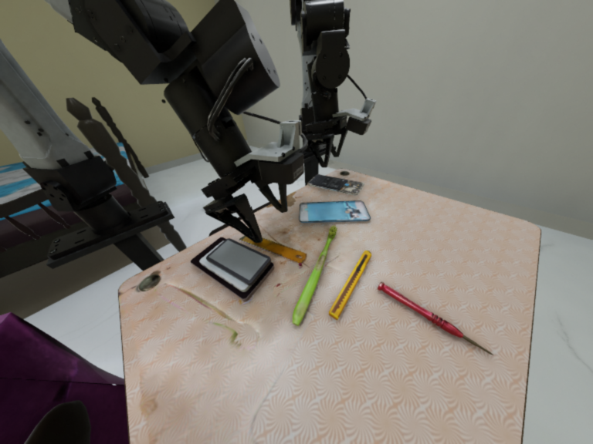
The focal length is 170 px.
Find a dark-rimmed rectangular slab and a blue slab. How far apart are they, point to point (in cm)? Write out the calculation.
Dark-rimmed rectangular slab: at (195, 260), depth: about 30.7 cm
Blue slab: at (320, 208), depth: about 41.4 cm
Difference across the image: about 25.9 cm
Depth difference = 41.4 - 30.7 = 10.7 cm
Total distance = sqrt(difference across the image^2 + depth difference^2) = sqrt(25.9^2 + 10.7^2) = 28.0 cm
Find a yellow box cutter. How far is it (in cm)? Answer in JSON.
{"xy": [344, 298], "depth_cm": 23.7}
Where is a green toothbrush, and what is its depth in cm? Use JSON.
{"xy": [298, 317], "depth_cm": 22.2}
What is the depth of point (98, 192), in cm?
32.0
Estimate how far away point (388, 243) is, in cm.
31.6
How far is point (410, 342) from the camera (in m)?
0.200
